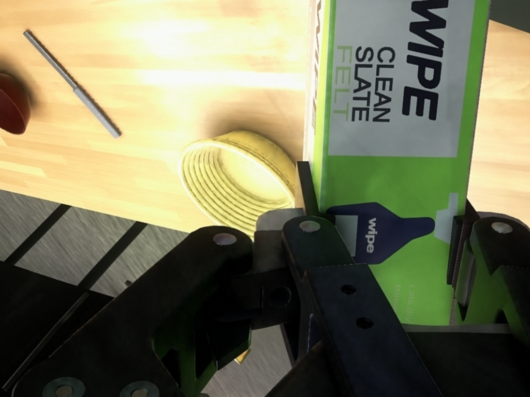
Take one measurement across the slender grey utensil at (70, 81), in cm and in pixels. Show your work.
True span ≈ 22.6 cm
Edges: (25, 31), (119, 136)
Span in the image = sqrt((119 - 25)^2 + (136 - 31)^2) = 141 px
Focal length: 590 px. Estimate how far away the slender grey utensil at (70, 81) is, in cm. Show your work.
Depth = focal length * true span / span in the image = 590 * 22.6 / 141 = 94.6 cm
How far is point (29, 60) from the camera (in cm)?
102.5
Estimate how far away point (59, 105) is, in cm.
108.5
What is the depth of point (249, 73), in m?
0.777
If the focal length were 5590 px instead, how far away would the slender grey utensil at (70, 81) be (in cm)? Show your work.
Depth = focal length * true span / span in the image = 5590 * 22.6 / 141 = 896.0 cm
